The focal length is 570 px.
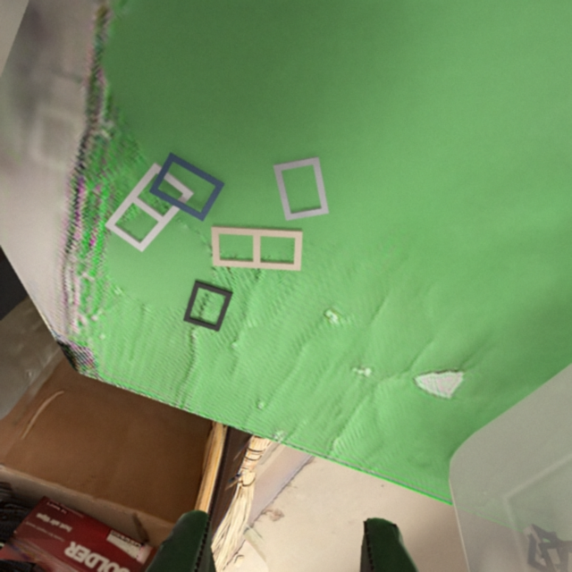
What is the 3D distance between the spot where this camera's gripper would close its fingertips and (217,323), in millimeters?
123

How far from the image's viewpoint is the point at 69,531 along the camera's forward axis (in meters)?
0.593

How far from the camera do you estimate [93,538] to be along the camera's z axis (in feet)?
1.966

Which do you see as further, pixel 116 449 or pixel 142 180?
pixel 116 449

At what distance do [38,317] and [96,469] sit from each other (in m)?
0.186

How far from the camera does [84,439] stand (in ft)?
2.237

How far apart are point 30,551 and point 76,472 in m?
0.094

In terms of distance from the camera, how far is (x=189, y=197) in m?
0.183

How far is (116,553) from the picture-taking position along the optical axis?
1.975 feet

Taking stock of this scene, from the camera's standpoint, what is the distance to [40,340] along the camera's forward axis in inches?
25.49

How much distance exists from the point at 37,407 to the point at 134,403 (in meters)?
0.122

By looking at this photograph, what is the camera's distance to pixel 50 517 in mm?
597

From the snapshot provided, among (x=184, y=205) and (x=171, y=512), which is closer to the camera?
(x=184, y=205)

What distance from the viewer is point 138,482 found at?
663 millimetres

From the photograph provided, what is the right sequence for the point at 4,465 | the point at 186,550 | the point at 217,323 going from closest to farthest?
1. the point at 186,550
2. the point at 217,323
3. the point at 4,465

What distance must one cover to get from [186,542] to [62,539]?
1.915 feet

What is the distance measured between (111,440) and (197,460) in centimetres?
11.1

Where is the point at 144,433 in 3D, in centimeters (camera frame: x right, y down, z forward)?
(-18.0, 18.7, 72.9)

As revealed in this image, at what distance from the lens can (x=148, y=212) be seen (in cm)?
18.7

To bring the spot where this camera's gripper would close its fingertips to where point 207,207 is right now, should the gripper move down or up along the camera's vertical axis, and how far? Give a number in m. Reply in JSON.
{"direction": "up", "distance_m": 0.067}

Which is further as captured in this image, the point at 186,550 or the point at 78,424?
the point at 78,424

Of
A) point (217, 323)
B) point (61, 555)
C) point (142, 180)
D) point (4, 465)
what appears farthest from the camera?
point (4, 465)

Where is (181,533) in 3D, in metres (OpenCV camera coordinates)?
(-0.015, 0.037, 0.085)

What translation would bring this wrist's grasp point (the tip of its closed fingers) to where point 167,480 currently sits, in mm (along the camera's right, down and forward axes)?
(-141, 189, 588)

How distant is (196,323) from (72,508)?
1.677 ft

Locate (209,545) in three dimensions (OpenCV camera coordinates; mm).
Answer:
(-12, 40, 89)
